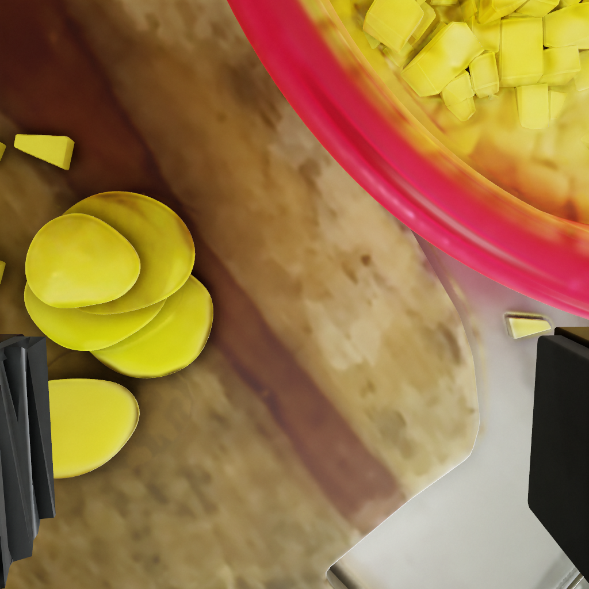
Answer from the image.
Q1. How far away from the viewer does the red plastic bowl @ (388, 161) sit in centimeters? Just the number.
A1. 15.8

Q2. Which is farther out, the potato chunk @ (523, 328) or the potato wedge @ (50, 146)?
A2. potato chunk

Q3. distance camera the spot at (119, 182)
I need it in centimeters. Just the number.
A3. 23.3

